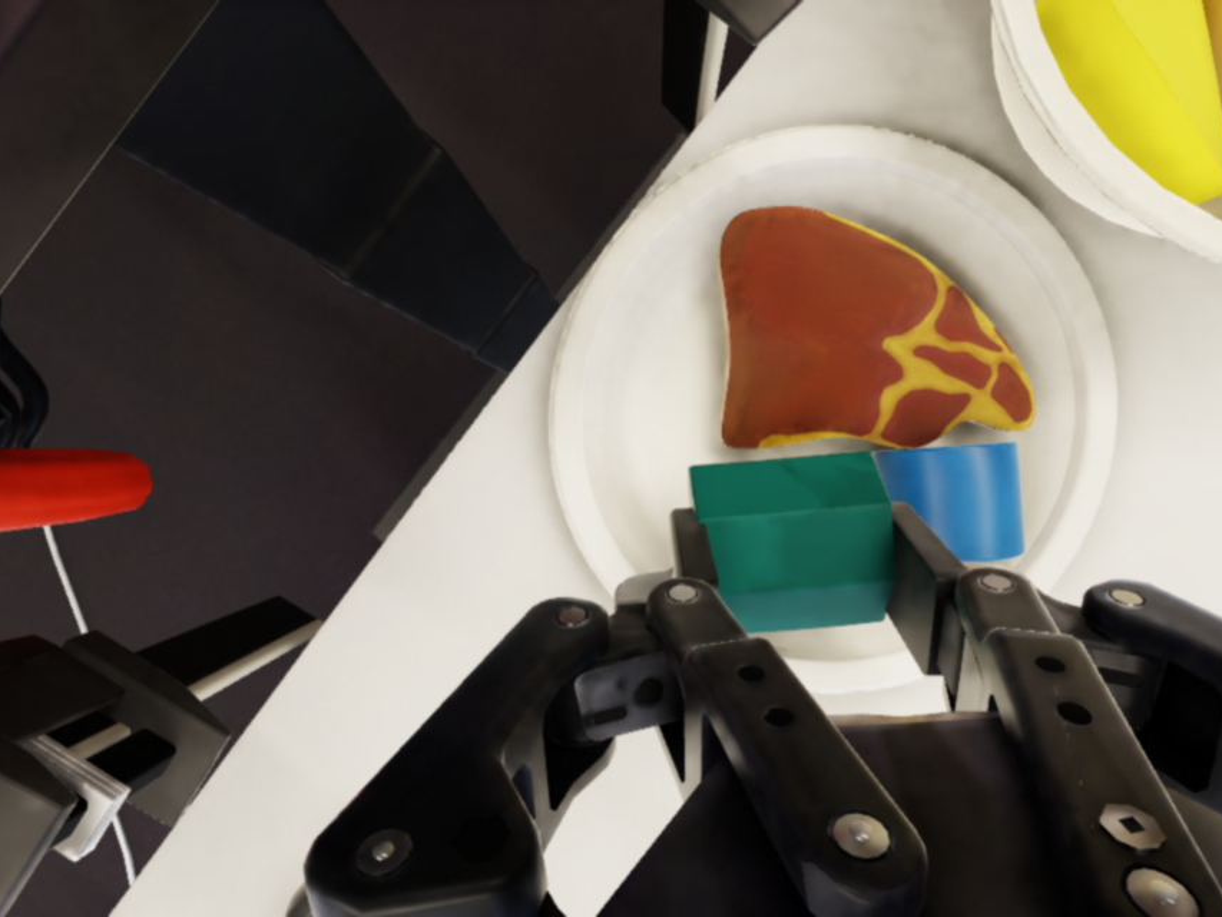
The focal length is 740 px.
Tell me if the reddish-brown toy food at (827, 348) is wider than 120 millimetres.
No.
What's the distance from my viewpoint to the reddish-brown toy food at (827, 348), in millimeters? Just the number.
194
